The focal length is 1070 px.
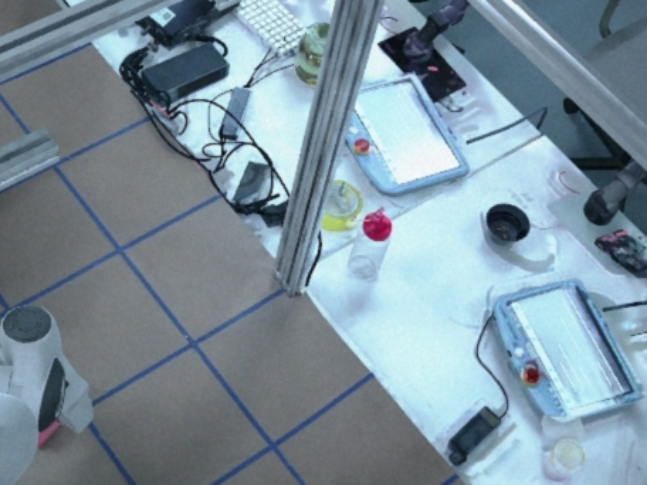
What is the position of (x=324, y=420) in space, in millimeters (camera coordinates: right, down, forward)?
(1, 321, 1938)

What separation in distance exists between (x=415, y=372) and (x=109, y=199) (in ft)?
2.273

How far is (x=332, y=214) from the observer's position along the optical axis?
2.226m

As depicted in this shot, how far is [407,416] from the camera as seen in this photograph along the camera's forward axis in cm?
197.0

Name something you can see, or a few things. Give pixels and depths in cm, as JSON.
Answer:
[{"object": "light blue framed tablet", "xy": [389, 114], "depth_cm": 240.9}, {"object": "black bowl", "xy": [517, 216], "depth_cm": 232.7}, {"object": "cup", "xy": [571, 453], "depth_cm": 199.4}]

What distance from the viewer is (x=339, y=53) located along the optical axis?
1.525 m

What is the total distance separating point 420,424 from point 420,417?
0.015 metres

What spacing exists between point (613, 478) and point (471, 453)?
280 millimetres

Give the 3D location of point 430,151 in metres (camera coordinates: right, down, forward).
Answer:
(0.236, -0.201, 2.370)

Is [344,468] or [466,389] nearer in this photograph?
[344,468]

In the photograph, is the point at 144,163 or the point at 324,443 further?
the point at 144,163

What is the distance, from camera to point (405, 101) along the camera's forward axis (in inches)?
95.94

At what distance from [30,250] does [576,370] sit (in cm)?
108.6

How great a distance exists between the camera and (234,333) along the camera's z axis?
2004 millimetres

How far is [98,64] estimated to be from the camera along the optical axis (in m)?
2.301

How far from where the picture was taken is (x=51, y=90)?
224.4cm

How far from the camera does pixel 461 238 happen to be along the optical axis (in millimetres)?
2305

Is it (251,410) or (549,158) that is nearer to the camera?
(251,410)
